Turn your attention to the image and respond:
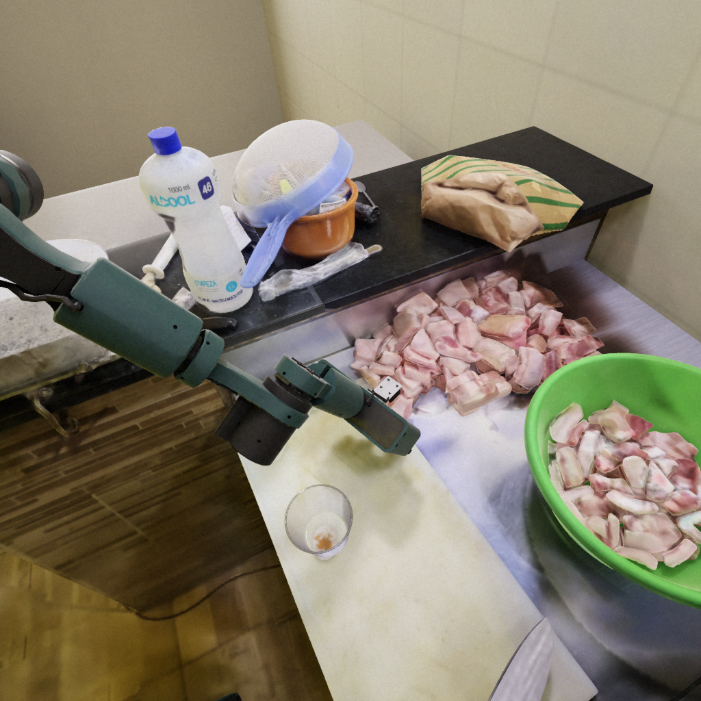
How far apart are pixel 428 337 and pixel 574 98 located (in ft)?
2.01

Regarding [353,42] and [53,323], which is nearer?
[53,323]

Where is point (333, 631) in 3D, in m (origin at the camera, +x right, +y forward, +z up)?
(-0.021, 0.520, -0.348)

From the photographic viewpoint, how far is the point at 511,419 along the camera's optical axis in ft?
2.33

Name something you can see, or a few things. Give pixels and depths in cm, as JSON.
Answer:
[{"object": "sieve", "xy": [311, 161], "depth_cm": 59.9}, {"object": "steel knife", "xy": [528, 670], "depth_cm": 43.1}, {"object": "brown paper bag", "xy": [529, 208], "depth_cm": 65.7}, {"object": "clear tumbler", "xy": [331, 513], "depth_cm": 61.1}, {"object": "translucent white plastic bottle", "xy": [207, 257], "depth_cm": 56.2}]

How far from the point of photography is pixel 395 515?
0.61 meters

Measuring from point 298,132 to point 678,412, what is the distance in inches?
27.12

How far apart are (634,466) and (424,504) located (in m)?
0.28

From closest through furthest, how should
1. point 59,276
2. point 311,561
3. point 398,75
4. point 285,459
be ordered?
point 59,276
point 311,561
point 285,459
point 398,75

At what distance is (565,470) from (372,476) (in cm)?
27.6

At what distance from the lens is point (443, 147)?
136.1 cm

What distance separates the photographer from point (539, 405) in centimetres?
56.3

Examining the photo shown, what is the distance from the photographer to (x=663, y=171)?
760mm

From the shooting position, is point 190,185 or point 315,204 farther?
point 315,204

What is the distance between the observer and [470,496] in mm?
629

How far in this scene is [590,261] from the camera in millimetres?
979

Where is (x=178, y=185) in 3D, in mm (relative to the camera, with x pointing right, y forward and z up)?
(-197, 481, 189)

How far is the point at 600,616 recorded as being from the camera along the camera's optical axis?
1.706 feet
